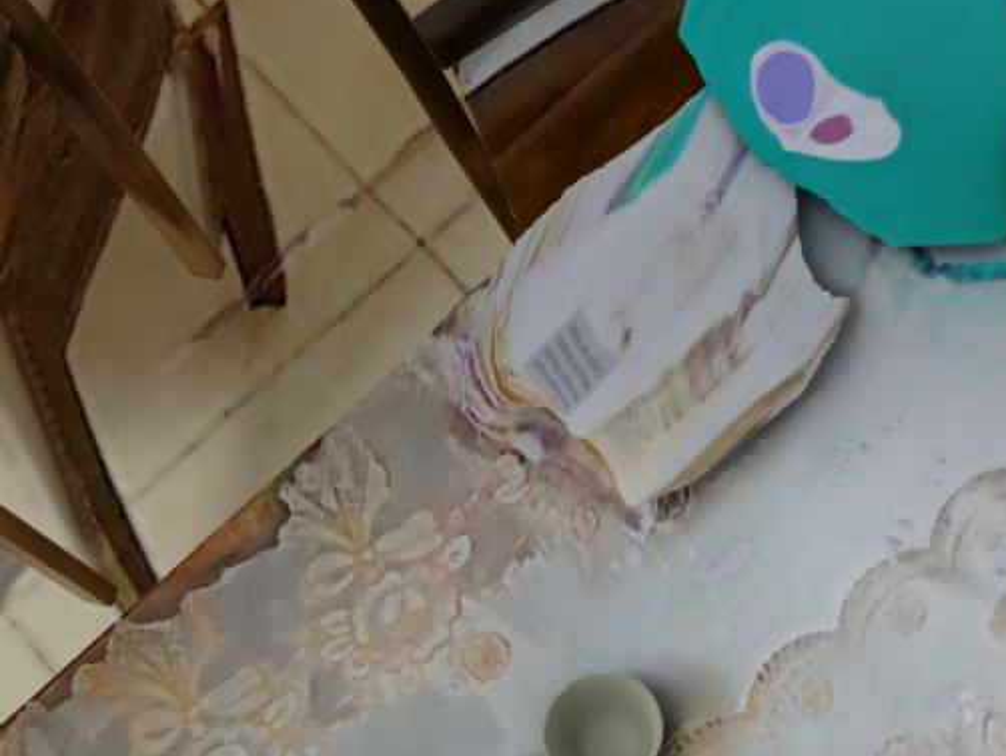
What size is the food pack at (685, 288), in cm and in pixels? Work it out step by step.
Actual span ≈ 20.7 cm
Opposite edges: (516, 458), (792, 182)
Span in the image = √((792 - 516)² + (458 - 182)²) = 390 px
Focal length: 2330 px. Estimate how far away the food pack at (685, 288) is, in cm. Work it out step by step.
Depth = focal length · actual span / span in the image = 2330 · 20.7 / 390 = 123.7 cm
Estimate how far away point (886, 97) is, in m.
1.238
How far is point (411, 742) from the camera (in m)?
1.212
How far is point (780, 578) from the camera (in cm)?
120.3
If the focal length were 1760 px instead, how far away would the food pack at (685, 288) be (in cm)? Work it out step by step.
Depth = focal length · actual span / span in the image = 1760 · 20.7 / 390 = 93.4 cm
